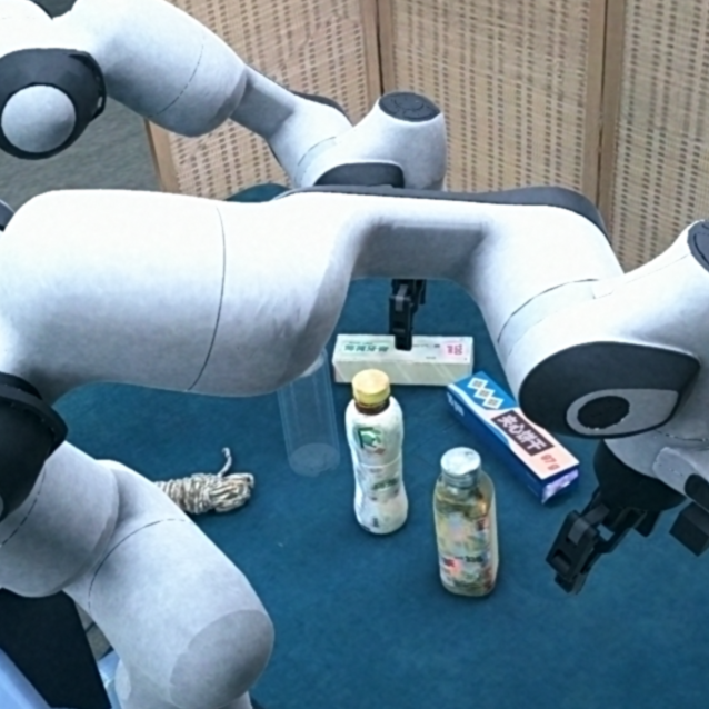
how far pixel [341, 51] from the white bottle at [382, 433]
=> Around 105.7 centimeters.
Which object lies further away from the lens, pixel [328, 689] or pixel [23, 61]?
=> Pixel [328, 689], I'd say.
How far away from the viewer does the white bottle at [382, 433] sit?
=> Depth: 130.8 centimeters.
